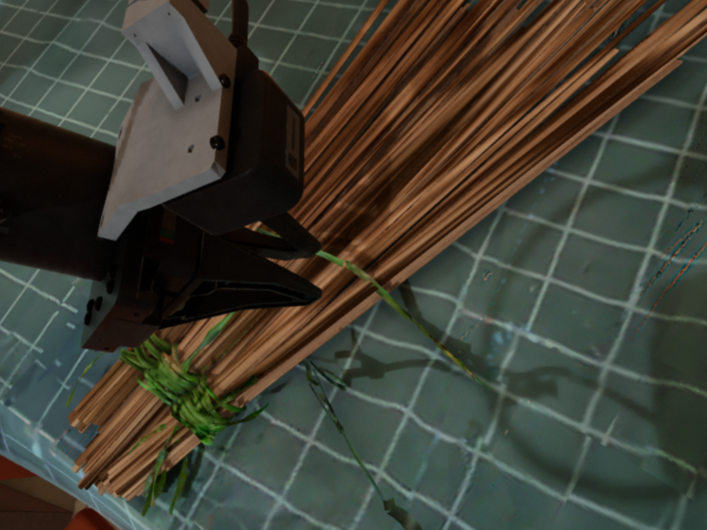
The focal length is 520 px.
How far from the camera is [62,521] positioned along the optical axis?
967 millimetres

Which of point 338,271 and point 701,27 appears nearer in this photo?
point 338,271

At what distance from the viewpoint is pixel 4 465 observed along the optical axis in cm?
46.9

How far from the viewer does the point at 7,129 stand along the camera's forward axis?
18.0 centimetres

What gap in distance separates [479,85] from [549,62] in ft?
0.173

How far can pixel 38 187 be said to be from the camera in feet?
0.591

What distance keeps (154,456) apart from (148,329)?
0.150 meters

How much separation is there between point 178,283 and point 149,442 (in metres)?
0.166

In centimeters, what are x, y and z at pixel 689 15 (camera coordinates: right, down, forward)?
(23.2, -17.3, 37.2)

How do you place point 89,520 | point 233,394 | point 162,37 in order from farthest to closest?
1. point 89,520
2. point 233,394
3. point 162,37

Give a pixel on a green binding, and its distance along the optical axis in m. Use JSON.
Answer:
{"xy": [148, 364], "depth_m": 0.338}

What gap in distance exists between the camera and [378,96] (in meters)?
0.400

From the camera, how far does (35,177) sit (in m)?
0.180

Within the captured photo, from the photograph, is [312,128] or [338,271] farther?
[312,128]

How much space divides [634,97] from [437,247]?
178mm

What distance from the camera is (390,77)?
15.92 inches

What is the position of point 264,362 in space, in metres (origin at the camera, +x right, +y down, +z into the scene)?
(-0.056, 0.061, 0.321)

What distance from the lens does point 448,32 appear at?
0.445 m
